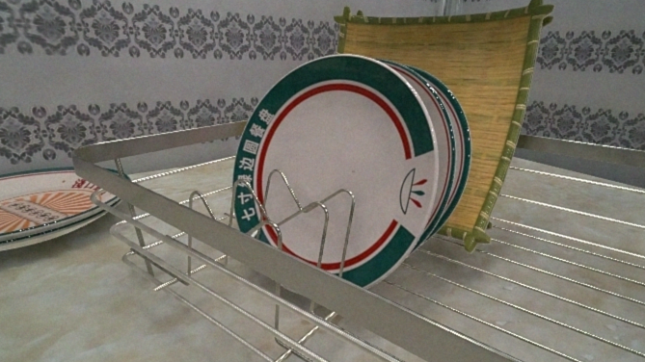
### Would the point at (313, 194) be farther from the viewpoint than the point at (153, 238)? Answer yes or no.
No.

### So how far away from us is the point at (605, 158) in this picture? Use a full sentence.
In this image, the depth of the point at (605, 158) is roughly 0.315 m.

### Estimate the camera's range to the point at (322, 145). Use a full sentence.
Looking through the camera, the point at (322, 145) is about 0.292 m away.

